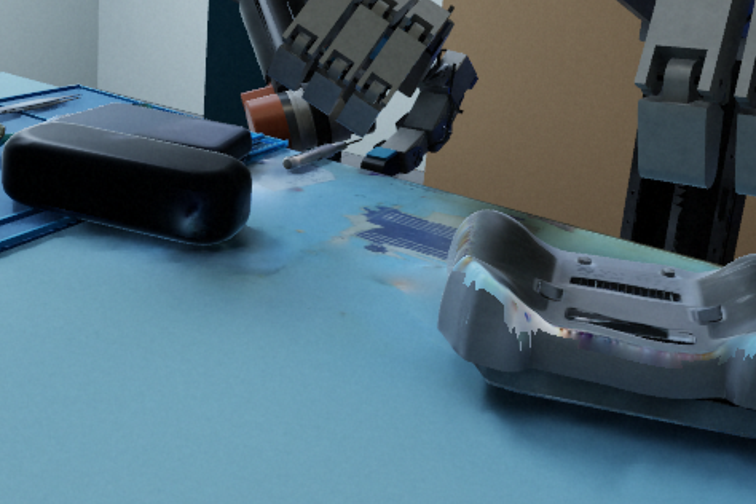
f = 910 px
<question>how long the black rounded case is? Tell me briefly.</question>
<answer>Somewhere around 14.4cm.</answer>
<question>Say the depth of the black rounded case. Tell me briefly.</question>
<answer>Looks like 48.9cm.</answer>
